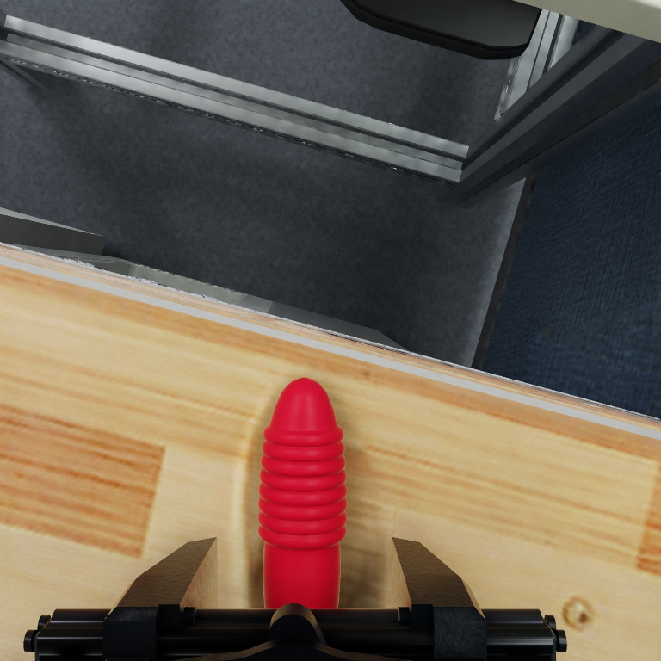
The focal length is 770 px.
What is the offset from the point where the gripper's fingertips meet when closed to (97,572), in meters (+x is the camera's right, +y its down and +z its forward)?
(-0.058, 0.002, 0.016)

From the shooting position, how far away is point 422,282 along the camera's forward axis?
0.95 m

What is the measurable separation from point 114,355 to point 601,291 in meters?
0.37

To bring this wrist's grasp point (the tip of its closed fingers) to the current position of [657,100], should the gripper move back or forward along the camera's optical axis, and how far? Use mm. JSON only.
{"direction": "forward", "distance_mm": 192}

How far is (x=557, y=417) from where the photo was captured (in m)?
0.21

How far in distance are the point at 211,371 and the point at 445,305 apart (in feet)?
2.50

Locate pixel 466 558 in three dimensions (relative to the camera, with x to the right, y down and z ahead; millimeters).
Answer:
(38, 63, 215)

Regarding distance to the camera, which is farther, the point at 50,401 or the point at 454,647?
the point at 50,401

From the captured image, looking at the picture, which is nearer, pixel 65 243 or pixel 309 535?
pixel 309 535

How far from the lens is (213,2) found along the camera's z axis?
929mm

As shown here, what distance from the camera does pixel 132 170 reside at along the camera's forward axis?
3.084 ft

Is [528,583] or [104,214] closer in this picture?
[528,583]

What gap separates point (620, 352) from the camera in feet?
1.44

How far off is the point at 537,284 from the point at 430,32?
17.26 inches

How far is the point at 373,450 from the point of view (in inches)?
8.40

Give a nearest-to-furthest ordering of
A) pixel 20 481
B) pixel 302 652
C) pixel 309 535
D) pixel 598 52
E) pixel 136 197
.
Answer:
pixel 302 652 → pixel 309 535 → pixel 20 481 → pixel 598 52 → pixel 136 197

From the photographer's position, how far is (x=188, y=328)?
21.1cm

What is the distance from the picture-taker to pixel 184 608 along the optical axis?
156mm

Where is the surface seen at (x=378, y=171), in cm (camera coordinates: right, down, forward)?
(5.8, -19.3, 94.2)

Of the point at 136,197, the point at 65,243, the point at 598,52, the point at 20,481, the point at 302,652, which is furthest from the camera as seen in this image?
the point at 136,197

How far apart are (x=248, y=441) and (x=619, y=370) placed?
11.27 inches

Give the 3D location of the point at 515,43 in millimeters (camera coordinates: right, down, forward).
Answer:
(57, -88, 237)

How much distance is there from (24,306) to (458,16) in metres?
0.15

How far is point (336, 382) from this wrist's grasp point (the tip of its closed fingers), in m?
0.05

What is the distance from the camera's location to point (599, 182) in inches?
22.05

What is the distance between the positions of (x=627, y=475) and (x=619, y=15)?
5.20 inches

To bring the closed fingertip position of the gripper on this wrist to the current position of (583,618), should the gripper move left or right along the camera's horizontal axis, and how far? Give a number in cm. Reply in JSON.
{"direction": "right", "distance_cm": 7.8}
